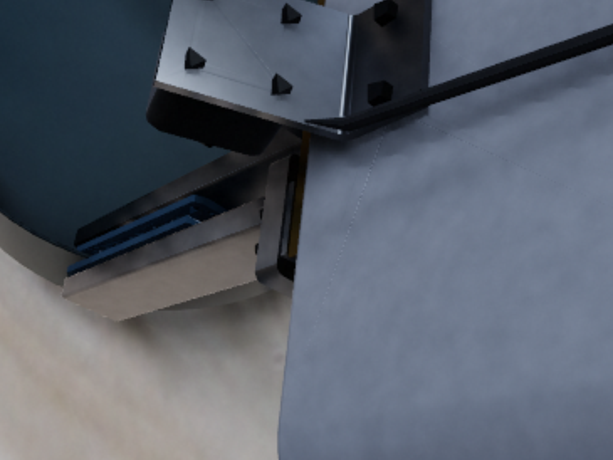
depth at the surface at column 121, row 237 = 25.4 centimeters
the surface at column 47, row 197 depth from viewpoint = 29.5 centimeters
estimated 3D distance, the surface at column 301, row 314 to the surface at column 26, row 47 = 19.0 centimeters
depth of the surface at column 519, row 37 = 15.5 centimeters
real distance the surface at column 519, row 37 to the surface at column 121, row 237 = 13.2 centimeters
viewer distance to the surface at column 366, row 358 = 15.2 centimeters
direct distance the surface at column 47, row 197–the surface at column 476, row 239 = 18.2 centimeters
